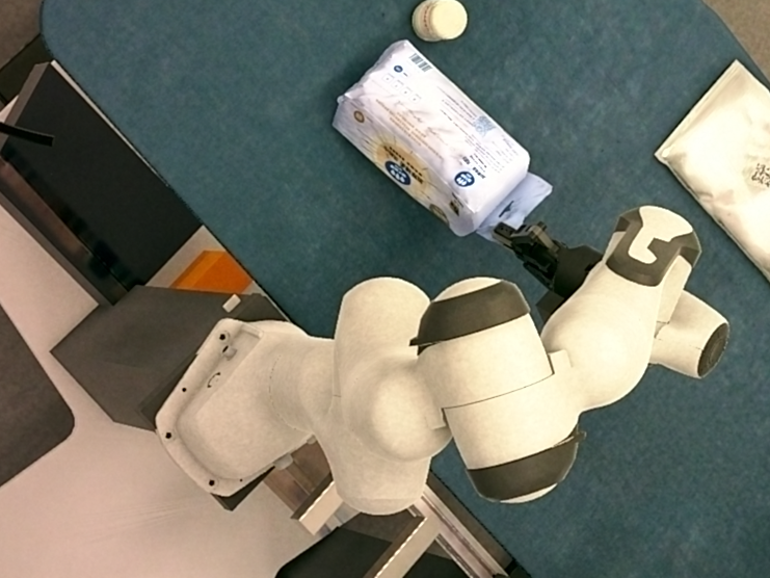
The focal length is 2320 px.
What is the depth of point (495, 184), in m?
2.81
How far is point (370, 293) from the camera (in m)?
2.50
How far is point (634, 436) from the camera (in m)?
3.11
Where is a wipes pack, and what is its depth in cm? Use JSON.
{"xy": [409, 117], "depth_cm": 280.2}
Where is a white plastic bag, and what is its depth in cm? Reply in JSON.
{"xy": [739, 177], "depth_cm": 315.3}
